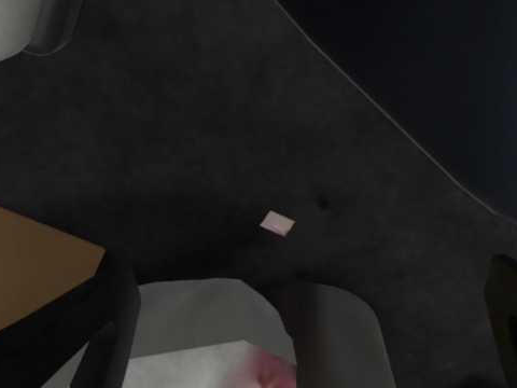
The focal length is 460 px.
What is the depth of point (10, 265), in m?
0.643
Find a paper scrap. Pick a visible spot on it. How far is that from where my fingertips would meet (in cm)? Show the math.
Where the fingertips would meet: at (311, 276), depth ≈ 11.6 cm
Paper scrap: at (281, 222), depth ≈ 72.6 cm
Forward = object depth − fingertip depth = 72.6 − 11.6 = 61.0 cm
Right of the fingertips ≈ -5.0 cm
Down from the fingertips ≈ 2.5 cm
Straight-line distance = √(forward² + right² + down²) = √(61.0² + (-5.0)² + 2.5²) = 61.3 cm
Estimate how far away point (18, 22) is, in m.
0.393
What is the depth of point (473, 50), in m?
0.191
